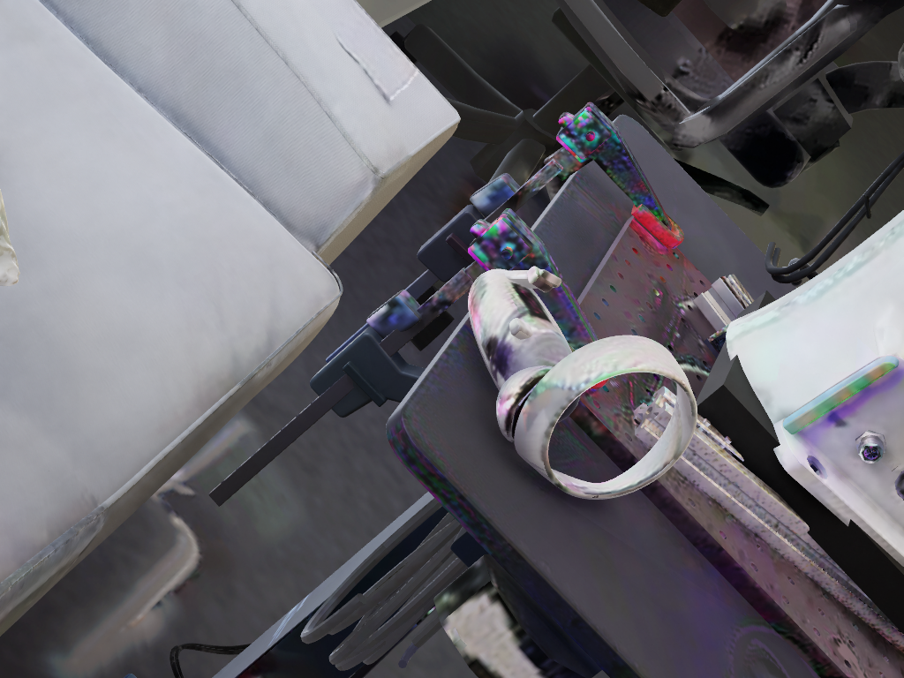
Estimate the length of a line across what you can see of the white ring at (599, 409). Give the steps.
True size ≈ 13.1 cm
Edges: (471, 325), (677, 460)
Size in pixels = √((677 − 471)² + (460 − 325)²) = 246 px
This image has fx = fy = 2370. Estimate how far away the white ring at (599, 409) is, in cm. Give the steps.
Distance = focal length × true size ÷ size in pixels = 2370 × 13.1 ÷ 246 = 126.2 cm
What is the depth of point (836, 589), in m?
1.370
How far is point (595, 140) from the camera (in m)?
1.523
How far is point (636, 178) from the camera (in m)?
1.532
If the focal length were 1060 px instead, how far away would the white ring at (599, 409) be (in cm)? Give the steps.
Distance = focal length × true size ÷ size in pixels = 1060 × 13.1 ÷ 246 = 56.4 cm
